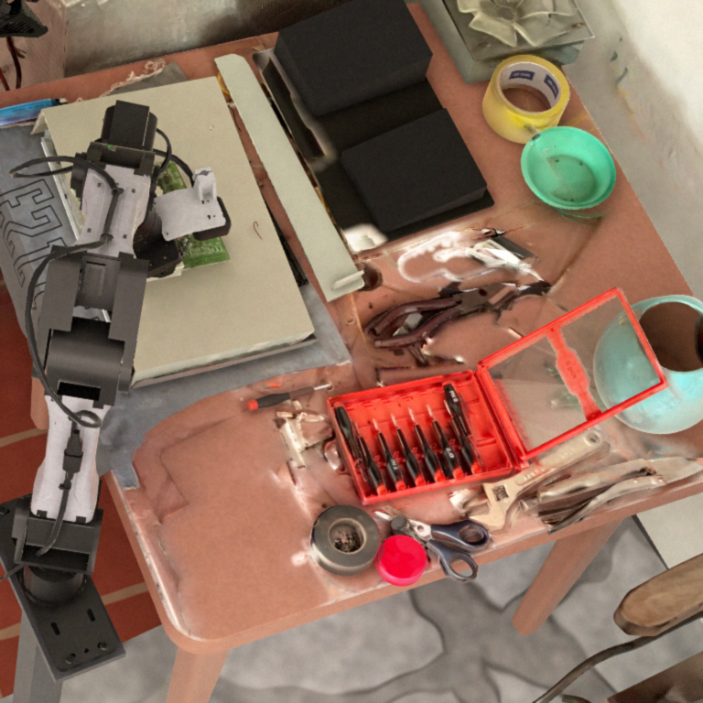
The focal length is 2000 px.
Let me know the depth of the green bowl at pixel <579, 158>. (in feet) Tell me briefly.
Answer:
The camera is separated from the green bowl at pixel <579, 158> by 8.4 ft.
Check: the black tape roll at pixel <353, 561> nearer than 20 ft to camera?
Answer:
Yes.
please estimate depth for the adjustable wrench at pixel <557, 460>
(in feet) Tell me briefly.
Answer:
The adjustable wrench at pixel <557, 460> sits 7.6 ft from the camera.
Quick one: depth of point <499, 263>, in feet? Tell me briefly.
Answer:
Point <499, 263> is at a depth of 8.1 ft.
